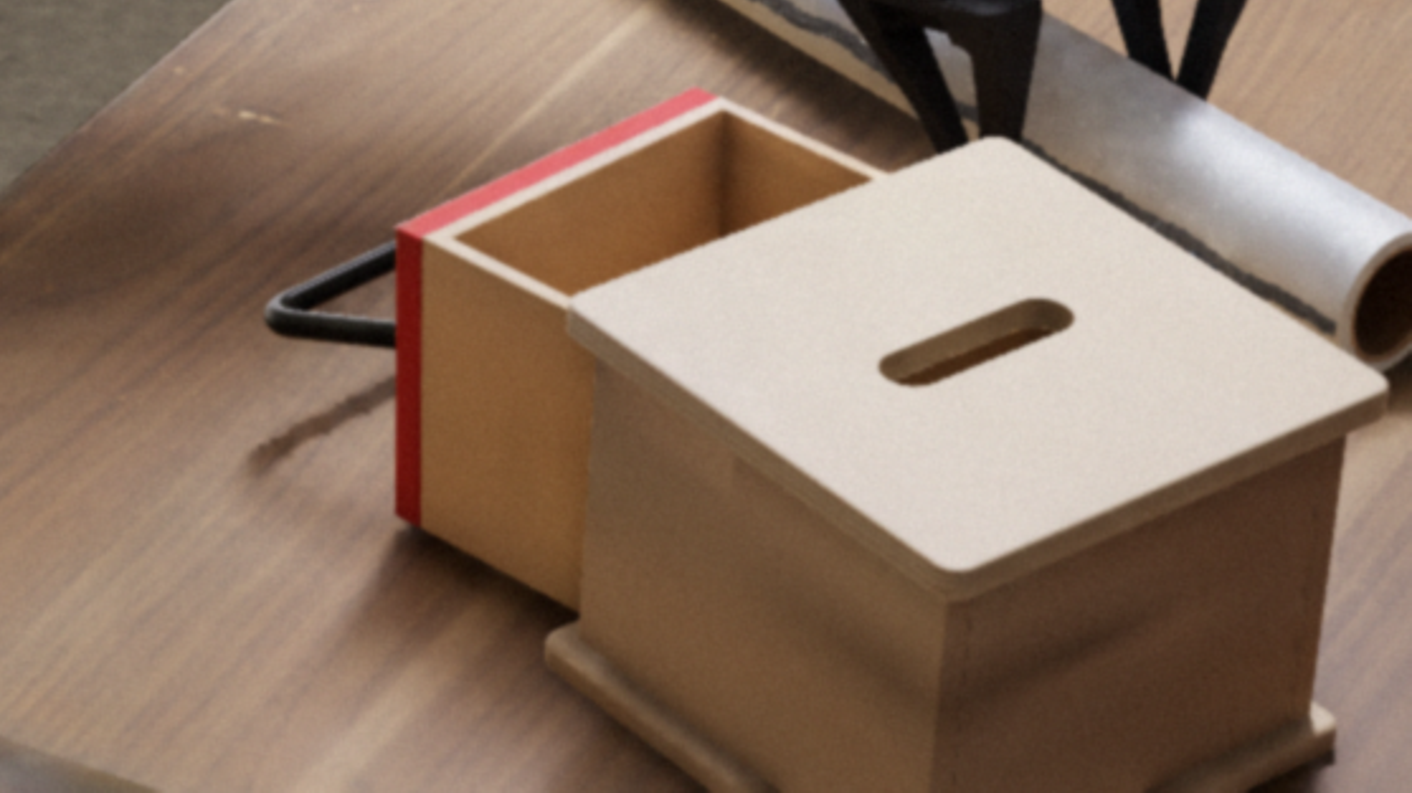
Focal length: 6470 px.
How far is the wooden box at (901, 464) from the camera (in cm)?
162.8
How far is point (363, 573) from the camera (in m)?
1.712
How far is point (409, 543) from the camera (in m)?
1.725
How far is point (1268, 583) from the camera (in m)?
1.628
